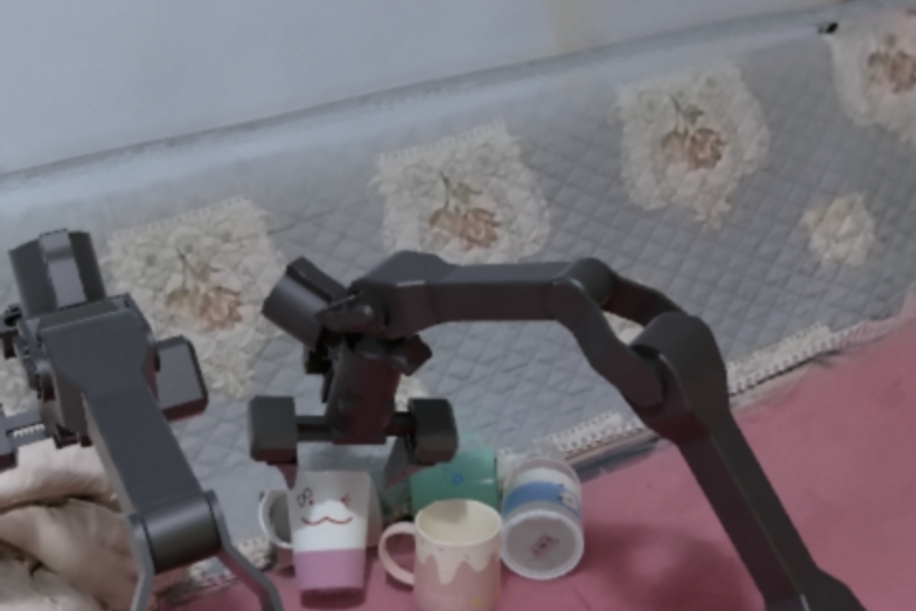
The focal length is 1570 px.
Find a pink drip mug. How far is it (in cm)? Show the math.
Position in the image: (445, 580)
Edges: (380, 558), (500, 562)
Size in the image = sqrt((500 - 380)^2 + (562 - 558)^2) = 120 px
Physical size ≈ 11.9 cm
Depth = focal length * physical size / size in the image = 1570 * 11.9 / 120 = 155.7 cm
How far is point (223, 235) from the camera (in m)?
1.618
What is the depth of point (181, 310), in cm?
161.7
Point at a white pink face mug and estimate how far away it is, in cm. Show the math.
Position in the image: (322, 506)
Edges: (314, 471), (314, 594)
Size in the image = 594 - 471 = 123 px
Physical size ≈ 11.3 cm
Depth = focal length * physical size / size in the image = 1570 * 11.3 / 123 = 144.2 cm
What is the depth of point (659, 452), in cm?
174.2
